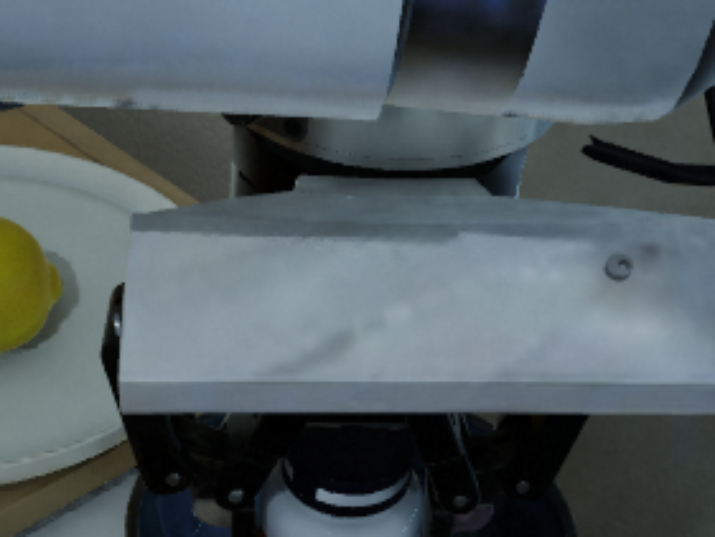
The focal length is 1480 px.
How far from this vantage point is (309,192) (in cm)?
31.4

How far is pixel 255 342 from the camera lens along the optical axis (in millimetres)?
286

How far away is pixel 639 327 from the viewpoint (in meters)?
0.296

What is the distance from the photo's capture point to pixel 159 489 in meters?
0.426

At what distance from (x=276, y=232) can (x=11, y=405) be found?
41.3 centimetres

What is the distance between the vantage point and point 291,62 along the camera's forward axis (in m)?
0.207

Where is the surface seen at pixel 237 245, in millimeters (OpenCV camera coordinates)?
(-24, -5, 296)

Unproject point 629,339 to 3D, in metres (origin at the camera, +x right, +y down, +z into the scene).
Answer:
(0.055, 0.014, 0.295)

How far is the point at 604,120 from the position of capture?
230 millimetres

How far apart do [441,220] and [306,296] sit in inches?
1.34

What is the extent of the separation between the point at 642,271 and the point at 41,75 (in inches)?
5.53

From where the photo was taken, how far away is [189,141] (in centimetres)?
100.2

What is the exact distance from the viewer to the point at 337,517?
0.437m

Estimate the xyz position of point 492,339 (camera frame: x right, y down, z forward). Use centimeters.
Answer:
(2.7, 1.4, 29.2)

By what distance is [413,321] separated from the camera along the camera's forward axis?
29.2 cm
